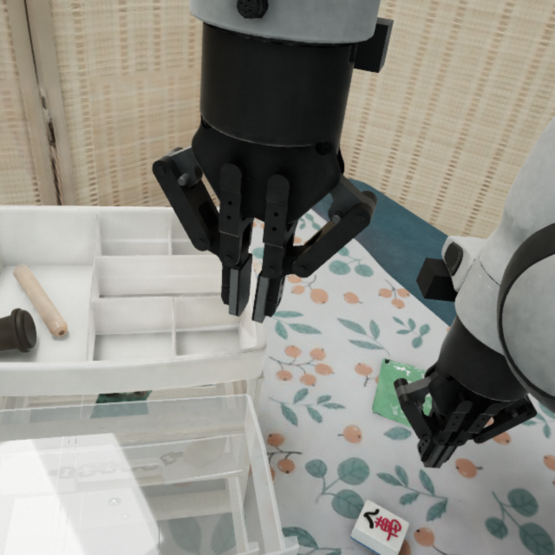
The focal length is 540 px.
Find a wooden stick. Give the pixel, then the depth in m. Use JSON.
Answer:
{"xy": [51, 315], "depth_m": 0.390}

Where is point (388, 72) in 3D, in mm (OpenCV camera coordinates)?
(214, -395, 1043)

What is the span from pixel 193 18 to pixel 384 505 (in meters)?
0.72

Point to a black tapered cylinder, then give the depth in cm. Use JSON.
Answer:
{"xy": [14, 330], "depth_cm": 35.5}

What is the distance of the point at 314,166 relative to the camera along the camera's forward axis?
280 millimetres

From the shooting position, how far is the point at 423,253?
896 millimetres

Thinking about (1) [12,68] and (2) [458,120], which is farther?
(2) [458,120]

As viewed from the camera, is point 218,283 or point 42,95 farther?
point 42,95

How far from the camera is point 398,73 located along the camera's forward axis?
1038 millimetres

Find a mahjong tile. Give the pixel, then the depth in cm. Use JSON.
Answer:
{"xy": [383, 528], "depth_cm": 48.8}

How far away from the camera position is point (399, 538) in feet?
1.58

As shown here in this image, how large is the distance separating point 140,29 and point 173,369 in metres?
0.60

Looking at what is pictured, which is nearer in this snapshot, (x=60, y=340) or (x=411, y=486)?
(x=60, y=340)

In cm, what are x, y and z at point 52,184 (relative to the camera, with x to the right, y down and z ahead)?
(-34.5, -14.3, 83.1)

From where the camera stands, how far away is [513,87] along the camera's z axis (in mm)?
978

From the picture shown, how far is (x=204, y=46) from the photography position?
0.830ft

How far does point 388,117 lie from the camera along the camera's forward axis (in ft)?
3.58

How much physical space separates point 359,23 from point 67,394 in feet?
0.93

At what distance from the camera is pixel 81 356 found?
379 millimetres

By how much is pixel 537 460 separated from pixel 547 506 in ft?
0.18
